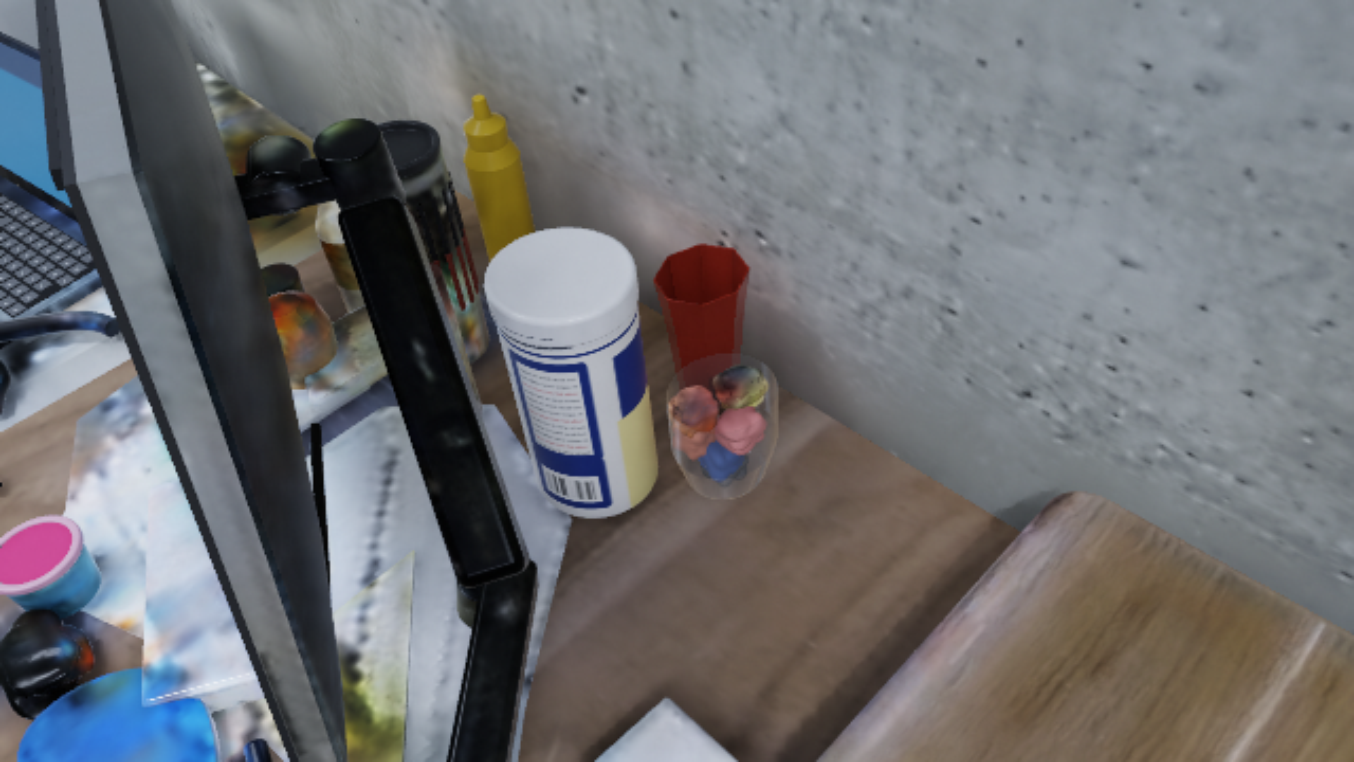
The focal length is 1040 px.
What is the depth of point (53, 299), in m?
1.23
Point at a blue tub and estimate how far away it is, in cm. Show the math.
Pixel: (30, 551)
Edges: (50, 516), (50, 609)
Span in pixels = 609 − 516 = 93 px
Real span ≈ 7.4 cm
Depth = focal length × real span ÷ span in pixels = 1040 × 7.4 ÷ 93 = 82.8 cm
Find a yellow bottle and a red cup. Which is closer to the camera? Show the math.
Yellow bottle: pixel (496, 170), depth ≈ 99.1 cm
Red cup: pixel (703, 327), depth ≈ 85.2 cm
Depths: 85.2 < 99.1
Answer: red cup
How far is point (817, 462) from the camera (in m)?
0.90
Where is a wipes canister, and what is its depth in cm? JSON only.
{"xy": [542, 297], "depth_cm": 72.8}
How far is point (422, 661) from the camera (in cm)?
78.7
